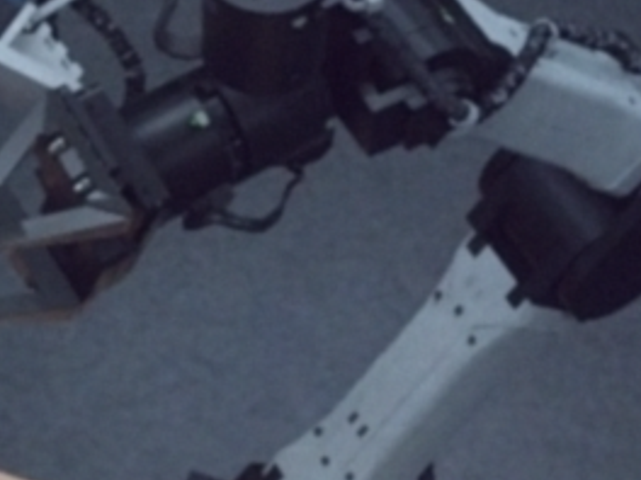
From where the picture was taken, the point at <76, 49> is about 3.22 m away.
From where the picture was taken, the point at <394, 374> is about 1.83 m away.
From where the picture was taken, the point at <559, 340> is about 3.08 m away.
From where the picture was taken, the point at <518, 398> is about 3.03 m away.
